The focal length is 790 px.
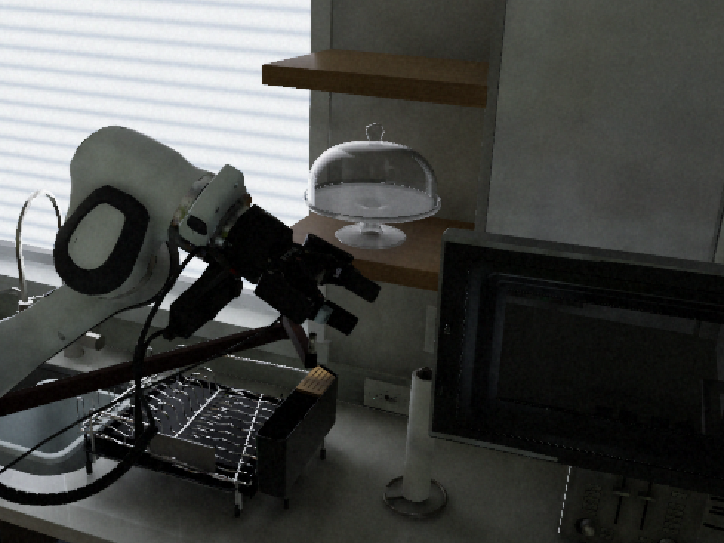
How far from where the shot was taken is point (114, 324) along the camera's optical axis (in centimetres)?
223.6

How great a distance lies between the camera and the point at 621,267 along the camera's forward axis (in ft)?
2.700

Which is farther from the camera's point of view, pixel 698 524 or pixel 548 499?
pixel 548 499

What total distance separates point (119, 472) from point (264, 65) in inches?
35.01

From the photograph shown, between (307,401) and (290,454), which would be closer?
(290,454)

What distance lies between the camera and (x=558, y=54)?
49.21 inches

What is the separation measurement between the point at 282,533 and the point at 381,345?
0.538 meters

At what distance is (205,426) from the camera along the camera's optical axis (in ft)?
5.678

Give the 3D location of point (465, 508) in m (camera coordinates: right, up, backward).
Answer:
(0.218, -0.497, -1.661)

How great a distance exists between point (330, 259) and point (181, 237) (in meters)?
0.158

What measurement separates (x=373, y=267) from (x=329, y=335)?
527mm

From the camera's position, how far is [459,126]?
5.521 feet

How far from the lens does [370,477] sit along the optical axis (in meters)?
1.750

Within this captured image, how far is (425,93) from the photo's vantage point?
135.0cm

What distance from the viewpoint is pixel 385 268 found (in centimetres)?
149.5

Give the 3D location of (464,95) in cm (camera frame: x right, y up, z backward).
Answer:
(17.3, 29.8, -132.7)
